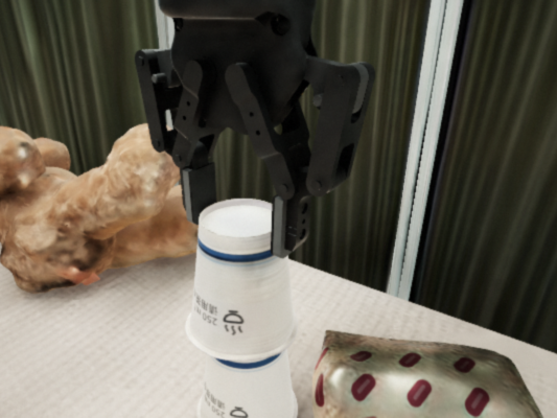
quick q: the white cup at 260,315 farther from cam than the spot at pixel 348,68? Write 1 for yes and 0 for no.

1

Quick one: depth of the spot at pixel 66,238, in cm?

I'd estimate 40.5cm.

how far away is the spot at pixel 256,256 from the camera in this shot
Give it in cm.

I'd estimate 22.2cm.

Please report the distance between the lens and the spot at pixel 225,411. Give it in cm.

It's roughly 27.0cm from the lens.

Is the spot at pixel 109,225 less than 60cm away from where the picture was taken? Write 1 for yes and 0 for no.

1

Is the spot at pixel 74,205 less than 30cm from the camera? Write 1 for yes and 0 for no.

0

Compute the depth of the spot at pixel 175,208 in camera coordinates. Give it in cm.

45.4cm, roughly.

